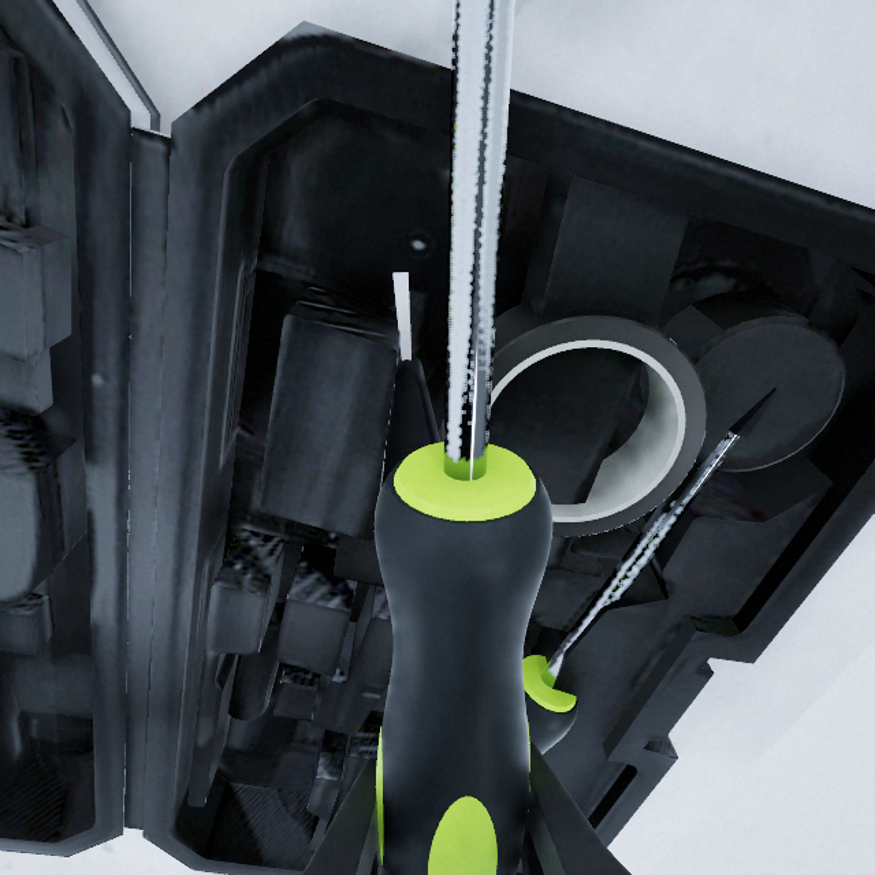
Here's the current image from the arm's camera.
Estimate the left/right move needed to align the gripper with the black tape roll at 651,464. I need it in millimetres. Right: 44 mm.
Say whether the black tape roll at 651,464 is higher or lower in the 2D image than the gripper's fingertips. Higher.
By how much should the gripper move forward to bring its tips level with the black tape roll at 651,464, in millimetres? Approximately 27 mm.
